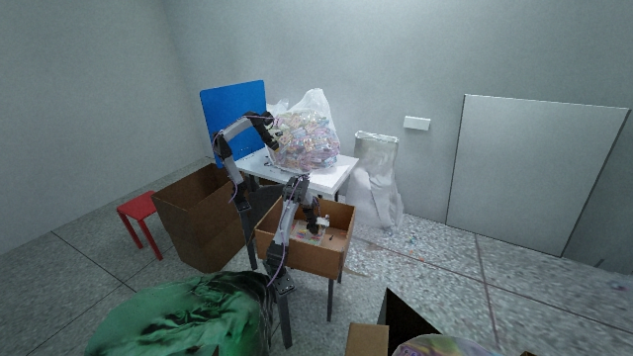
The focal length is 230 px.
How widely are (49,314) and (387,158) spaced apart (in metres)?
2.62

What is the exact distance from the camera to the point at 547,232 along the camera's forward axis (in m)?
1.87

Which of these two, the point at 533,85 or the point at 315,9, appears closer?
the point at 533,85

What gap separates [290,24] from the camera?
2.03 metres

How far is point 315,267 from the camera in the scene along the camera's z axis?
3.864 feet

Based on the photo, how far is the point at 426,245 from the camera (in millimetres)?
2024

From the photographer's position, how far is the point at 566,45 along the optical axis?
1.37 metres

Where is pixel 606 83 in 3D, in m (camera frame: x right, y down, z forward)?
(1.728, -0.562, 1.366)

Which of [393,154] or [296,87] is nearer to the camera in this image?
[393,154]

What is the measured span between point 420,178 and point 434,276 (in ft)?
2.79

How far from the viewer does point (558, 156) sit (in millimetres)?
1600

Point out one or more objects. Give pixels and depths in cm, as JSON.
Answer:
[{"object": "whitish-grey sack", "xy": [364, 188], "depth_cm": 210.3}, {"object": "red stool", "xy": [139, 204], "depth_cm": 179.1}]

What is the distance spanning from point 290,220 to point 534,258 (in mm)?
2187

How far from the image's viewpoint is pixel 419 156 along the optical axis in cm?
206.2

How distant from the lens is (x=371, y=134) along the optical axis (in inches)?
79.40

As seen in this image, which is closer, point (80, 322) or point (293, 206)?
point (293, 206)

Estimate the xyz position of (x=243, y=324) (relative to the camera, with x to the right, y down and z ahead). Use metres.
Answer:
(-0.319, 0.644, 1.006)

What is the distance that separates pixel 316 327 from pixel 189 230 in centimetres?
103.4
